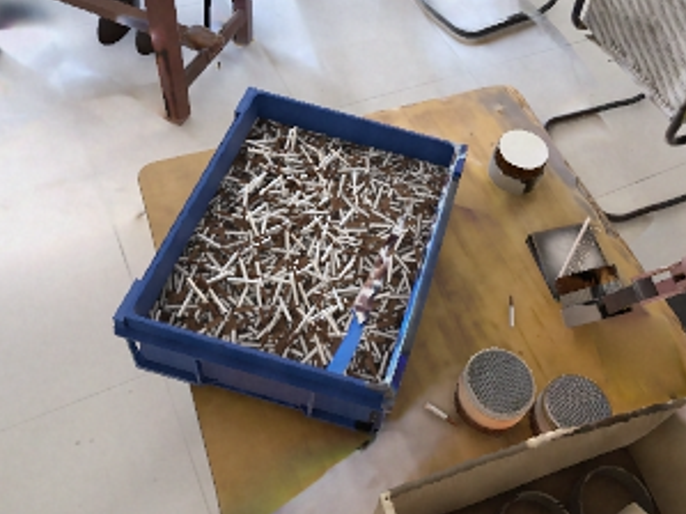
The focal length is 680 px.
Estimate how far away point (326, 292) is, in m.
0.771
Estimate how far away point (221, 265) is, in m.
0.778
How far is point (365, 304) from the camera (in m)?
0.772
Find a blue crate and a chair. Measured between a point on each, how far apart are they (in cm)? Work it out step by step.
Blue crate: at (260, 370), depth ≈ 69.6 cm
Chair: at (673, 44), depth ≈ 154.0 cm
Difference across the image ≈ 90.9 cm
Depth difference = 154.0 − 69.6 = 84.4 cm
Distance = √(difference across the image² + depth difference²) = √(90.9² + 84.4²) = 124.0 cm
